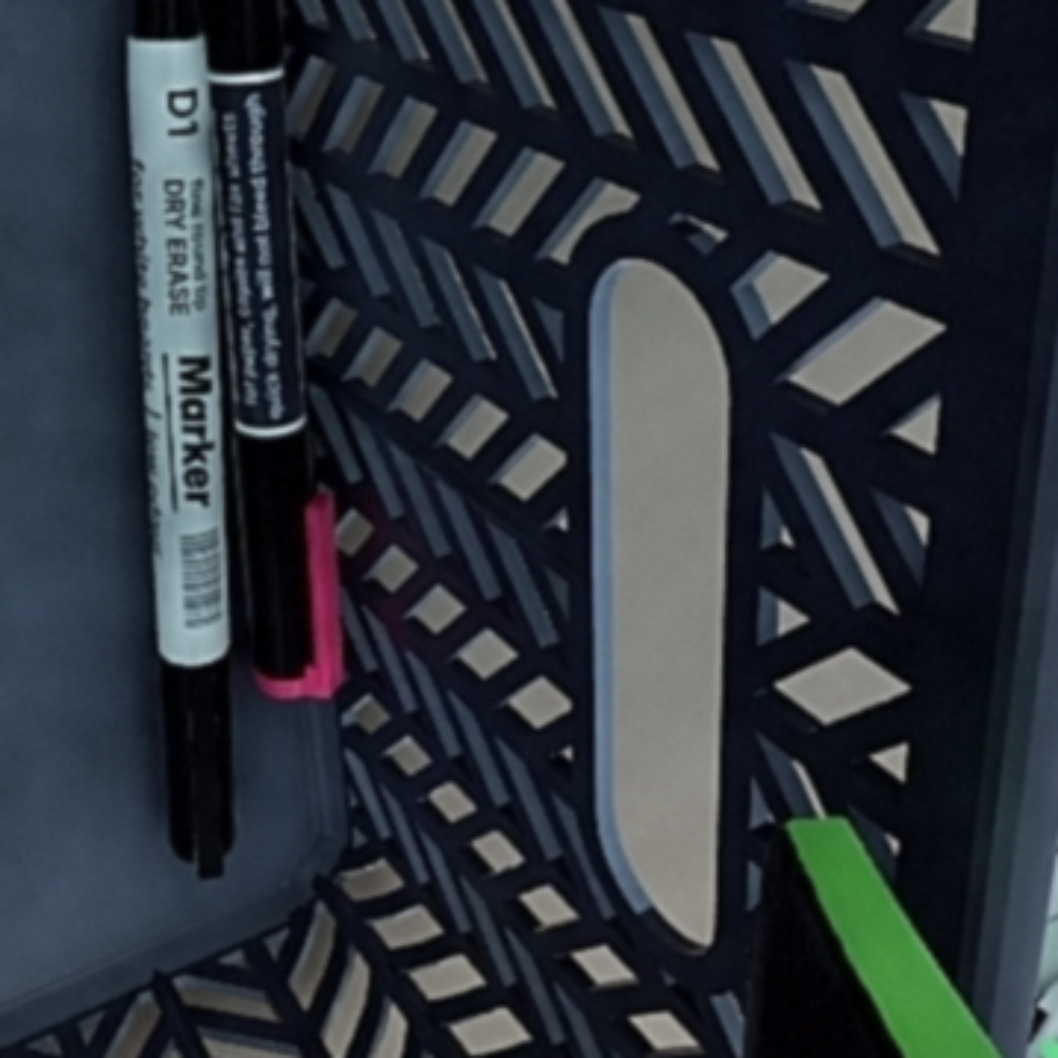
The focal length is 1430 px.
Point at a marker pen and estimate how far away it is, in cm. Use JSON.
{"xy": [175, 449], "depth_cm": 20.0}
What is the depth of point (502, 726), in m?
0.19
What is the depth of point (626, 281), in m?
0.25
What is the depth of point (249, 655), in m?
0.23
